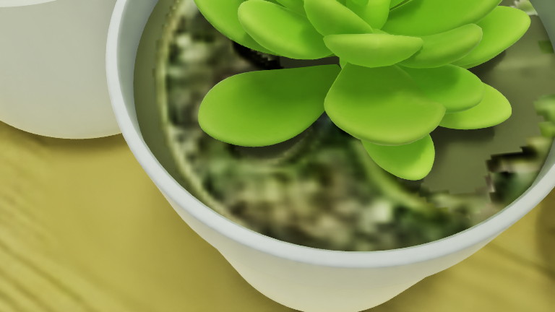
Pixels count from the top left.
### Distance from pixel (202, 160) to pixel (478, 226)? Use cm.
5 centimetres.

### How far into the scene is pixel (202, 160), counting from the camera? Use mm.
123 millimetres.

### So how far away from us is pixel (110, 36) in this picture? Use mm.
123 millimetres.

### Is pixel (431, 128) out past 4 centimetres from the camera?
Yes.

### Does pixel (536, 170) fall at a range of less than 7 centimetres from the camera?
No.

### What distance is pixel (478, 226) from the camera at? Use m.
0.10 metres.

